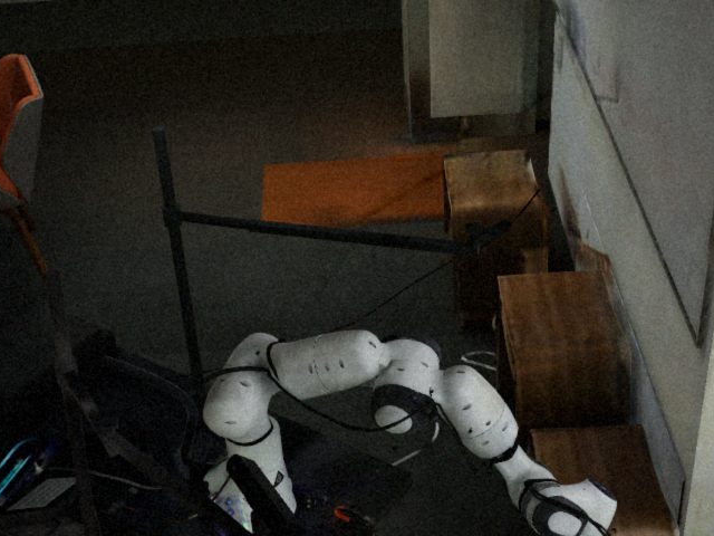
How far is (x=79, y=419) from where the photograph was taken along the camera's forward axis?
86.85 inches

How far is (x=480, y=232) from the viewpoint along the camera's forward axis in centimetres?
239.4

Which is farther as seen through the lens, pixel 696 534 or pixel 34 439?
pixel 696 534

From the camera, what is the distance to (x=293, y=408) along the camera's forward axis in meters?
3.954

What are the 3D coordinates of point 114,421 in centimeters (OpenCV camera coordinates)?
(-40.0, 25.3, 192.3)

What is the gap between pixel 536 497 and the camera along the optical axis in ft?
7.306

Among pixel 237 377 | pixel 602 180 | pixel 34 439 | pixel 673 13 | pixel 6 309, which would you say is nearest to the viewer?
pixel 237 377

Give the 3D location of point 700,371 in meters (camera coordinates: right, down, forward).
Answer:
(0.780, 0.235, 2.664)

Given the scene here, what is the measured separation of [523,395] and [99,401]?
3.932ft

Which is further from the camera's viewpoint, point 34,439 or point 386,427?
point 34,439

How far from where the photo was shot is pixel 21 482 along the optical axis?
253.6 cm

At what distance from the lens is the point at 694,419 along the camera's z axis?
2.729 metres

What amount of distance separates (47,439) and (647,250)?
163.8 cm

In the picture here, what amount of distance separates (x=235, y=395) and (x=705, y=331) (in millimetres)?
1094

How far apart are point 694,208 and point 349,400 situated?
1.662 metres

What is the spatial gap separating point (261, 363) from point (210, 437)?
52.0 cm

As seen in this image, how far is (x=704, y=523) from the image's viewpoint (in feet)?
9.365

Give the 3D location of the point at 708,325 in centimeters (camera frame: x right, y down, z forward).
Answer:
(77.4, 12.6, 257.5)

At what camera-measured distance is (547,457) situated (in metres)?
3.144

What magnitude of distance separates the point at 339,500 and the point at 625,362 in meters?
1.127

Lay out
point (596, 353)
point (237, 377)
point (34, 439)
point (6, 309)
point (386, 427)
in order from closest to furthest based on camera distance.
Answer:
point (386, 427)
point (237, 377)
point (34, 439)
point (6, 309)
point (596, 353)

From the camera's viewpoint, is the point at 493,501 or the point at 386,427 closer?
the point at 386,427

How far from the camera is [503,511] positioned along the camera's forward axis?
11.493ft
